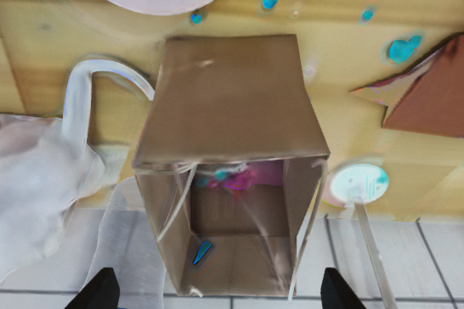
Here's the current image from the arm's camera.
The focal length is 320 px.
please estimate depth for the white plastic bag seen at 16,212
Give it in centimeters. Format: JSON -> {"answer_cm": 20.9}
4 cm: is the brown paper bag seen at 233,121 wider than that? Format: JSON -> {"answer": true}
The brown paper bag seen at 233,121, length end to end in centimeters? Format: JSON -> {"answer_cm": 18.3}
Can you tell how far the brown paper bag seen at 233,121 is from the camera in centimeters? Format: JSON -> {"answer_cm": 14.9}
